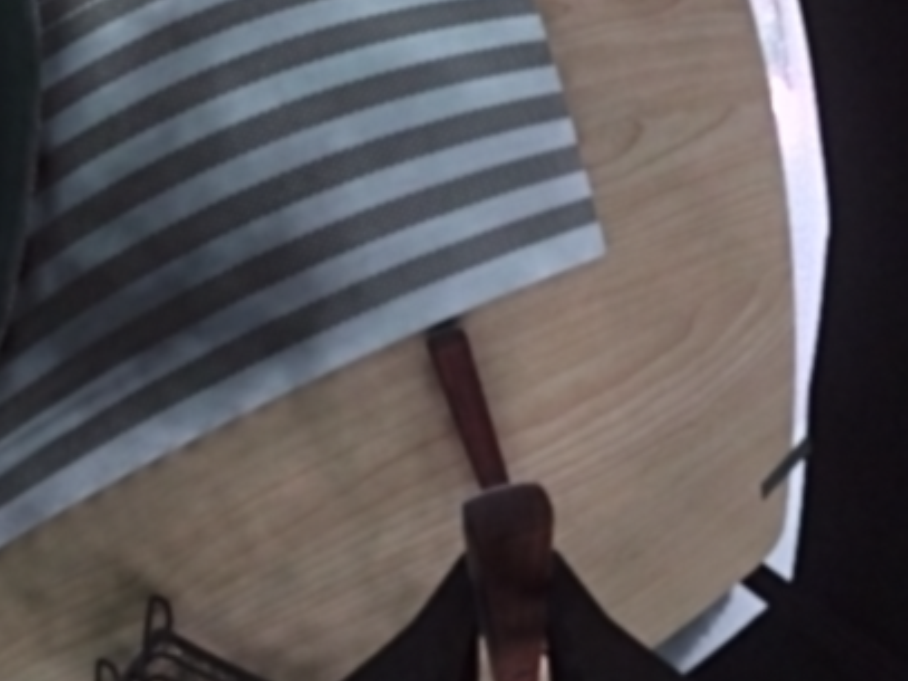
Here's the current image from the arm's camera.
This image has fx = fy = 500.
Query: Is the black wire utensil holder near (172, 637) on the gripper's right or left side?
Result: Left
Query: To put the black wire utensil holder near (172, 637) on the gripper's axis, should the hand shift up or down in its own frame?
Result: Down
